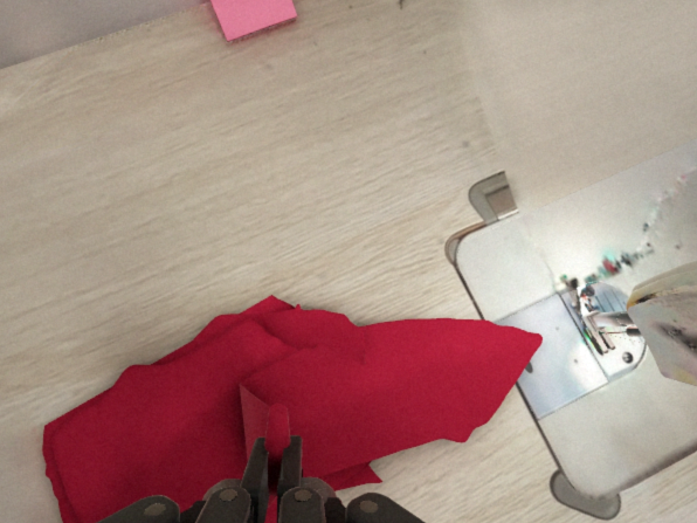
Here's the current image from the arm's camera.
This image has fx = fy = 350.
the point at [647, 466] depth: 9.3 inches
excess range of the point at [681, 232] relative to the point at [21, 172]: 1.8 inches
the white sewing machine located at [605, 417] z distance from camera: 9.4 inches
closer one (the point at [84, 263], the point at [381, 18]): The point at [84, 263]
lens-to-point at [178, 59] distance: 10.0 inches
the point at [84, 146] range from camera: 9.2 inches
